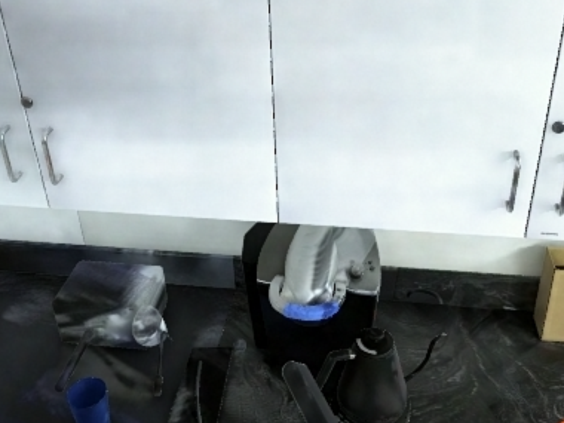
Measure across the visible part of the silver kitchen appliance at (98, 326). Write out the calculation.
Real size ≈ 26.7 cm
Edge pixels: (57, 325), (167, 330)
Size in pixels = √((167 − 57)² + (330 − 325)²) = 110 px
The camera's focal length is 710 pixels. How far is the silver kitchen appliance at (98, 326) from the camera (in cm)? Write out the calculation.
Distance = focal length × real size / size in pixels = 710 × 26.7 / 110 = 172.3 cm
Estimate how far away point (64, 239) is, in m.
1.860
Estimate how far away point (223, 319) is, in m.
1.751
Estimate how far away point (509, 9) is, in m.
1.062
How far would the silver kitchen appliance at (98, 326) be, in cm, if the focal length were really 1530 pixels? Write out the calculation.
Distance = focal length × real size / size in pixels = 1530 × 26.7 / 110 = 371.4 cm
